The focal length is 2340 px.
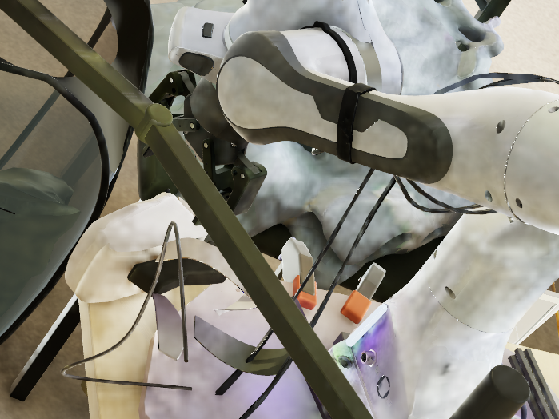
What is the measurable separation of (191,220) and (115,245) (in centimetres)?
11.0

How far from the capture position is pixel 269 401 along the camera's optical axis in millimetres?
2381

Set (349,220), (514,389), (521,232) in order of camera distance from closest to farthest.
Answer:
(514,389) < (521,232) < (349,220)

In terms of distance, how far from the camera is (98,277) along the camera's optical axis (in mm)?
2342

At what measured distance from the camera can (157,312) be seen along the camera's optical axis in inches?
91.21

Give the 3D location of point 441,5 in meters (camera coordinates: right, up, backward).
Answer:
(0.223, 0.281, -3.215)

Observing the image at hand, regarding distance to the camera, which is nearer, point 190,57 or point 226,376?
point 190,57

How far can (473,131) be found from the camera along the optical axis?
193.7cm

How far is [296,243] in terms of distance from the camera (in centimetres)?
256.7

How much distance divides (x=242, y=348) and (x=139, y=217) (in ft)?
0.552

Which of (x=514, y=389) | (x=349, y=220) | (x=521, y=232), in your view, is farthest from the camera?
(x=349, y=220)

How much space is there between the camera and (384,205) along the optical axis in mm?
3007

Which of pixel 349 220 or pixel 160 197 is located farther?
pixel 349 220

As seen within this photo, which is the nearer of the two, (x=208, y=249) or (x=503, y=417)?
(x=503, y=417)

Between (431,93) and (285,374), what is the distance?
31.33 inches

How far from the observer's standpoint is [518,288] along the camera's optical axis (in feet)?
7.480

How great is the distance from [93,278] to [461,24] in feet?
3.363

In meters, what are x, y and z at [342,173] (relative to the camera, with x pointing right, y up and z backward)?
(0.082, 0.047, -3.035)

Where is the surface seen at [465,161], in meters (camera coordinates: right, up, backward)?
(0.154, 0.040, -1.942)

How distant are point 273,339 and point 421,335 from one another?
7.37 inches

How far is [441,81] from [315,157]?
0.742 ft

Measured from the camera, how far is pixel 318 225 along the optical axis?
3.032 metres

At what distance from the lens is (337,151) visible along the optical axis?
200.0 centimetres
